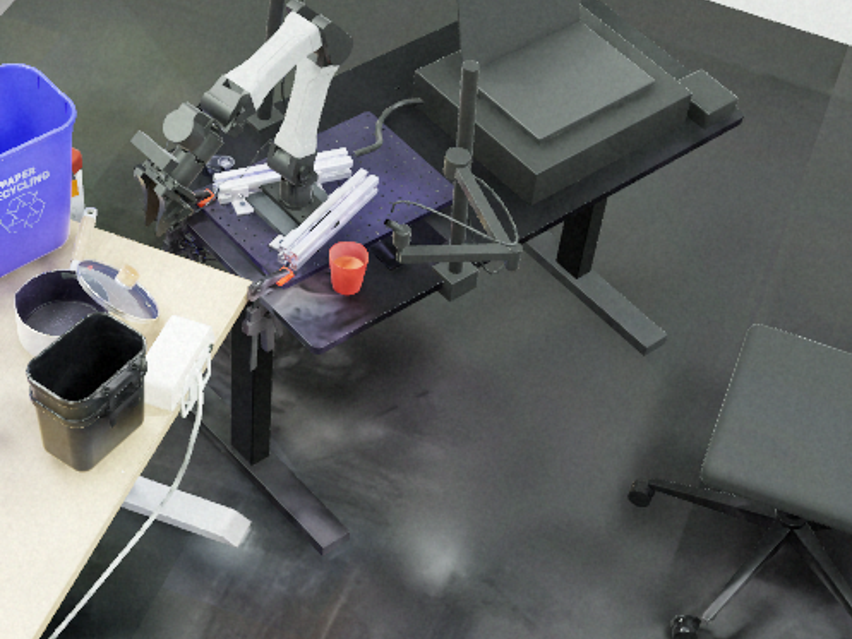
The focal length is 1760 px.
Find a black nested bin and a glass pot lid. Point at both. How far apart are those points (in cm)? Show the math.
Black nested bin: pixel (95, 357), depth ≈ 302.1 cm
Glass pot lid: pixel (114, 298), depth ≈ 313.8 cm
Offset in the image plane ≈ 11.2 cm
Depth offset = 313.8 - 302.1 = 11.7 cm
Straight-line distance = sqrt(offset in the image plane^2 + depth offset^2) = sqrt(11.2^2 + 11.7^2) = 16.2 cm
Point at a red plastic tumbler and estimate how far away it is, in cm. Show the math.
Pixel: (342, 271)
Edge pixels: (348, 241), (348, 294)
Size in the image = 294 - 241 = 53 px
Real size ≈ 10.1 cm
Depth = focal length * real size / size in the image = 1760 * 10.1 / 53 = 335.4 cm
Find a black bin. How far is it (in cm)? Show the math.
Pixel: (96, 434)
Edge pixels: (39, 433), (145, 407)
Size in the image = sqrt((145 - 39)^2 + (433 - 407)^2) = 109 px
Real size ≈ 18.2 cm
Depth = focal length * real size / size in the image = 1760 * 18.2 / 109 = 293.9 cm
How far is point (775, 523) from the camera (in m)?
3.94
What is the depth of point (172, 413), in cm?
311.6
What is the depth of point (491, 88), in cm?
365.1
